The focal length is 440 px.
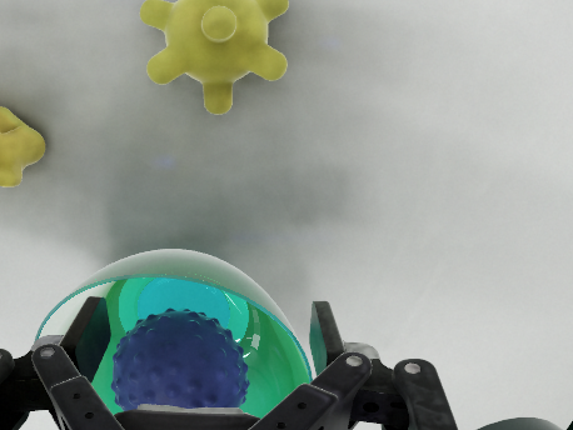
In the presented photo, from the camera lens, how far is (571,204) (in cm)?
29.8

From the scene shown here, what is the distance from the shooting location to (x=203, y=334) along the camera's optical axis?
0.784 feet

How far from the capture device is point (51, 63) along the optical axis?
22.2cm

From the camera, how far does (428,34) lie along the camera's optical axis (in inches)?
9.51

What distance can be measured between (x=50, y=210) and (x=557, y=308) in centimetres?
40.5

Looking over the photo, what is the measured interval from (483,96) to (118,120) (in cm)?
22.7

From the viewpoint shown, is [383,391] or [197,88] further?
[197,88]

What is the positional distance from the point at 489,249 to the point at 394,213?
8.6 centimetres

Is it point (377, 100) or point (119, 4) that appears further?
point (377, 100)

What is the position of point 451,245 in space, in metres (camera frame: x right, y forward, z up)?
(0.115, 0.296, -0.022)

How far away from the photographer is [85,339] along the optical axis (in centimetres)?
14.4

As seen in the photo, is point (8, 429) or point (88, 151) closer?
point (8, 429)

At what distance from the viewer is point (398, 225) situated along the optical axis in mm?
285

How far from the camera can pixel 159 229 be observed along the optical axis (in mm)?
268

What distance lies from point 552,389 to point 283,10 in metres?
0.43

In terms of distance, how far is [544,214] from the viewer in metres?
0.30

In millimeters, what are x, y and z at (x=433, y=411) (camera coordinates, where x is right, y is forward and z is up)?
(42, 111, -55)
